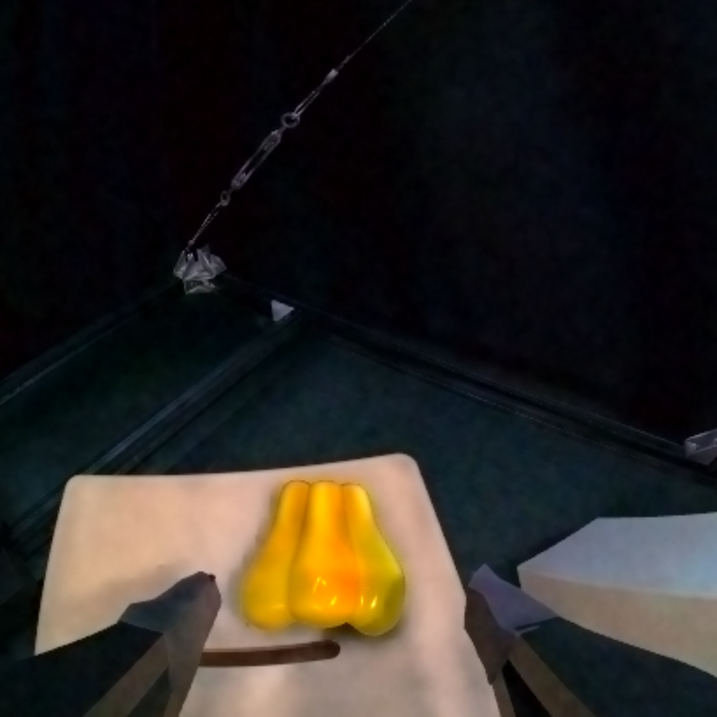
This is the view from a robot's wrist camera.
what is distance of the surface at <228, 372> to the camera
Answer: 326 mm.
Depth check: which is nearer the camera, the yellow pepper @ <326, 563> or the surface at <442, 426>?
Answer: The yellow pepper @ <326, 563>.
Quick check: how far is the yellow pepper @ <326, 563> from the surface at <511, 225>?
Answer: 249 mm.
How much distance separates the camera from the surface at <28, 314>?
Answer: 295 mm.
